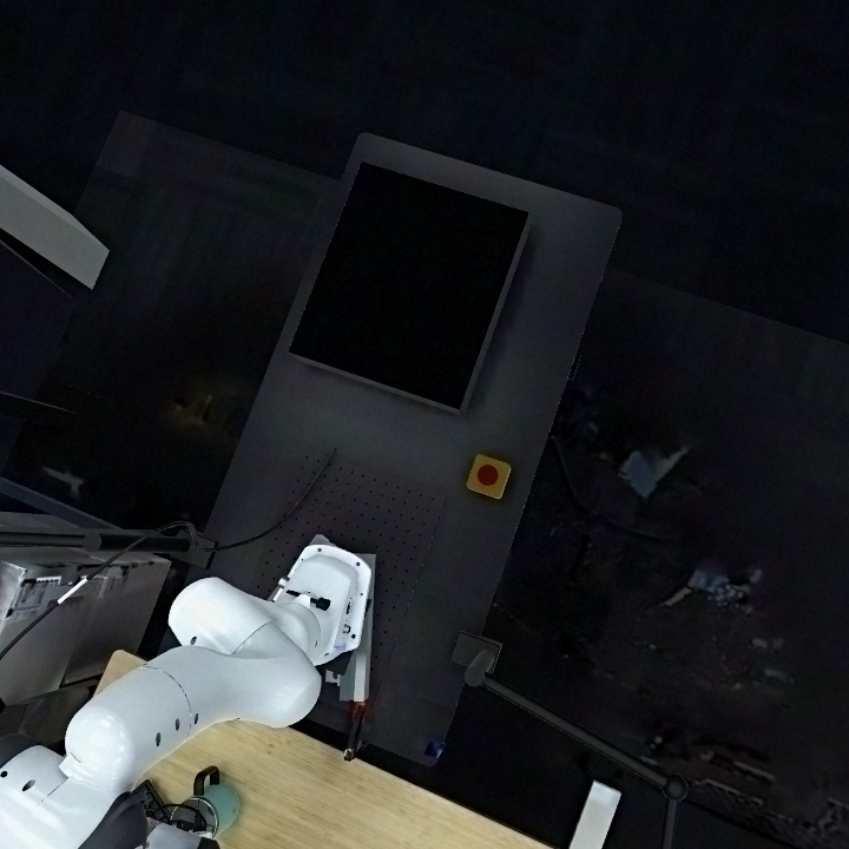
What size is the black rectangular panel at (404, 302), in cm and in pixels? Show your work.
True size ~ 42.8 cm
Opposite edges: (375, 386), (445, 186)
Size in pixels = sqrt((445 - 375)**2 + (386 - 186)**2) = 212 px
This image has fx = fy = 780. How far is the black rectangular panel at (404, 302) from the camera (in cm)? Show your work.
Distance from the camera = focal length * true size / size in pixels = 780 * 42.8 / 212 = 157.5 cm
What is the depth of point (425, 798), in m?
1.52
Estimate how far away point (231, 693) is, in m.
1.01
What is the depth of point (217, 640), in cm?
108.9
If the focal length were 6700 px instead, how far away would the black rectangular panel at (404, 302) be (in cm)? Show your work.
Distance from the camera = focal length * true size / size in pixels = 6700 * 42.8 / 212 = 1352.6 cm
